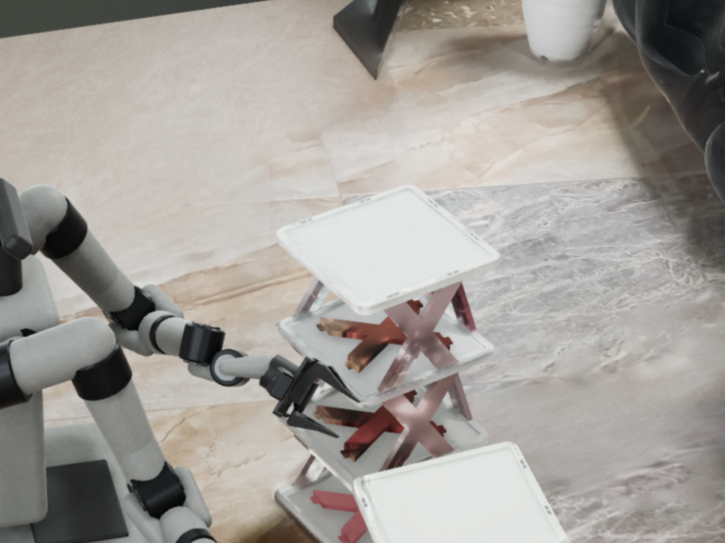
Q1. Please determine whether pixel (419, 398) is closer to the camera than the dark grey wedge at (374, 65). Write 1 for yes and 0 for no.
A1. 1

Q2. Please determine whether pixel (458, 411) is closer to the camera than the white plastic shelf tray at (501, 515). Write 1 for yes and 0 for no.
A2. 0

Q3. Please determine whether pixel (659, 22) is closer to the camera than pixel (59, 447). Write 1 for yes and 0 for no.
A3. 0

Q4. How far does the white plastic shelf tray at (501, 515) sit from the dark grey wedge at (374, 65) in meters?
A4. about 2.12 m

